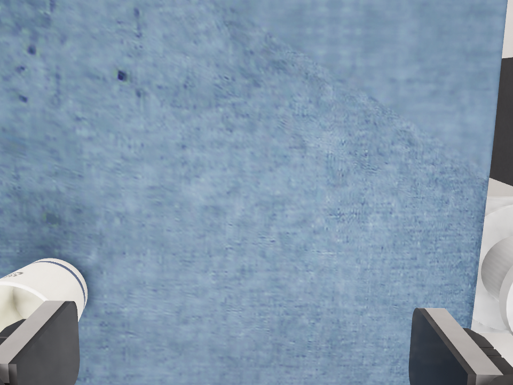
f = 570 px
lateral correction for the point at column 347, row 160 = Right.
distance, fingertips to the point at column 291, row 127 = 10 inches.
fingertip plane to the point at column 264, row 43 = 10 inches.
